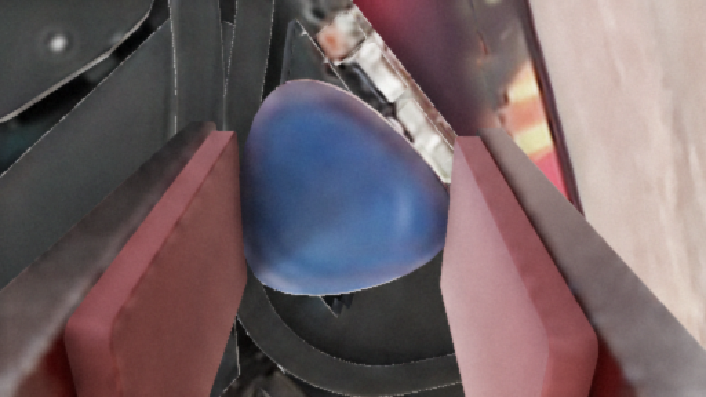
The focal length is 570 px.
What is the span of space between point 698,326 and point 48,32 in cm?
26.9

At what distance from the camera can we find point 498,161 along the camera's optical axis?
0.063m

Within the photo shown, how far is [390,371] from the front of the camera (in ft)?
0.509

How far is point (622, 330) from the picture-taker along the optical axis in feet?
0.117

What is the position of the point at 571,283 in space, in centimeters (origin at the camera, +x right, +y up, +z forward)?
(1.6, -0.6, 4.1)

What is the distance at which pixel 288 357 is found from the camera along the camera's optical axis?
14.2 centimetres

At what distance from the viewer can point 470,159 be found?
0.213 feet

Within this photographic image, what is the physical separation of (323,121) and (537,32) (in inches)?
5.93

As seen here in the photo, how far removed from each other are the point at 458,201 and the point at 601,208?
17.2 cm

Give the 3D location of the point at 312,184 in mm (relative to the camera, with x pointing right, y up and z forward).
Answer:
(-5, 2, 75)

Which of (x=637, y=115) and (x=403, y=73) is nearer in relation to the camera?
(x=403, y=73)

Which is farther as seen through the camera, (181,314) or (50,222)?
(50,222)

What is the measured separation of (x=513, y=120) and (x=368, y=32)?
0.068 m

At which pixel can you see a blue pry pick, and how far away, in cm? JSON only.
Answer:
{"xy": [298, 206], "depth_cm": 7.7}

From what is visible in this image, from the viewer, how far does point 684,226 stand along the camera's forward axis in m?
0.241

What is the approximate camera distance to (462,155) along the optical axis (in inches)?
2.66

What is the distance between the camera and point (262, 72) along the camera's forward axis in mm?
134

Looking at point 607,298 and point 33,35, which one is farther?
point 33,35
